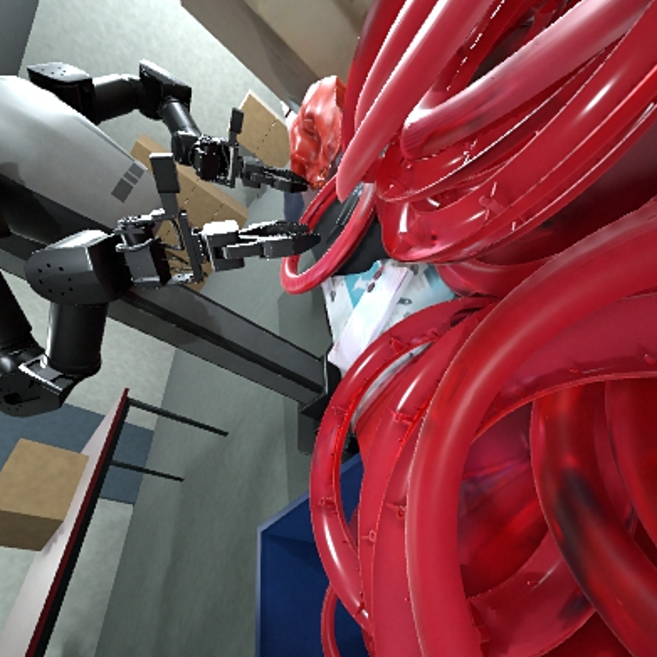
spatial distance the red ring @ (419, 326) to pixel (649, 24) (m) = 0.281
pixel (289, 246) range from camera (m) = 0.551
pixel (252, 649) farther than pixel (456, 419) by (m) = 1.199
the red ring @ (419, 326) camera depth (m) = 0.415
farther one between pixel (63, 588) and pixel (540, 283) = pixel (63, 588)
pixel (649, 24) distance from lens (m) = 0.166
real distance pixel (540, 283) to pixel (509, 652) (m) = 0.231
